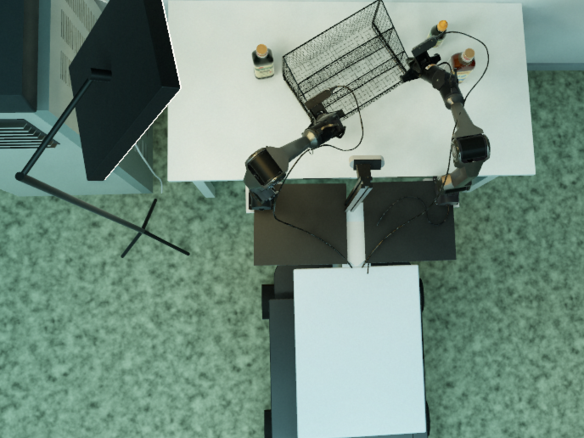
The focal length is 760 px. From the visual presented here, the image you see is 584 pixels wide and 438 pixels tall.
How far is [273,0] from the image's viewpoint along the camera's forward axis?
2.527 metres

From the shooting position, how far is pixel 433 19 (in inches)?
99.57

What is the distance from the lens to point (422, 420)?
2.385 meters

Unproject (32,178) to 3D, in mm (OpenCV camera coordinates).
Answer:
(-530, -85, 1650)

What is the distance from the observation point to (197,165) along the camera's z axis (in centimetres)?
247.6

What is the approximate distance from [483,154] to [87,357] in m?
1.873

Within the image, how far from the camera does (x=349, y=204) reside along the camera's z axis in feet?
7.382

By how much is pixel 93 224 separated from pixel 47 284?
0.292m

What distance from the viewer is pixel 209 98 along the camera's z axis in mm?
2497

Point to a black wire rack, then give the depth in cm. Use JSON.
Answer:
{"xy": [294, 92], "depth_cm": 245.4}

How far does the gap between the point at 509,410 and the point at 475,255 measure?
0.656 meters

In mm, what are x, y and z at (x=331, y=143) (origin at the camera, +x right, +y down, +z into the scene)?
(130, -245, 2485)

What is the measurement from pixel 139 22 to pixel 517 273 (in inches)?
88.27

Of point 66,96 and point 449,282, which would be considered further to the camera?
point 449,282

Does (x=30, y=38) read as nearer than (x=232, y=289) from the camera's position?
Yes

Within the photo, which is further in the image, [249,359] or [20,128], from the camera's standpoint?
[249,359]

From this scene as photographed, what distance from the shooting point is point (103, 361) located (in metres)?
3.155

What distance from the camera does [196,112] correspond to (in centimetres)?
249.2
